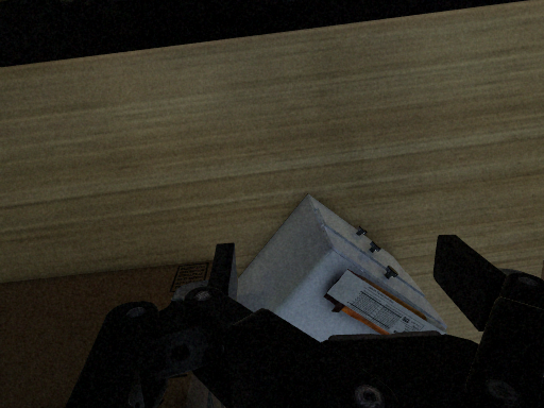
What distance separates pixel (120, 145) from the camera? Use centimetres. Use a full sentence. -> Relative to the camera, pixel (120, 145) sits at a depth of 46.0 cm.
Which object lies further away from the lens, pixel (159, 98) or the food packet at (366, 299)? Use a full sentence. -> Of pixel (159, 98) and the food packet at (366, 299), the one with the larger depth is pixel (159, 98).
please estimate depth for pixel (111, 254)
Use centimetres. Use a full sentence. -> From the look of it, pixel (111, 254) is 51.0 cm from the camera.
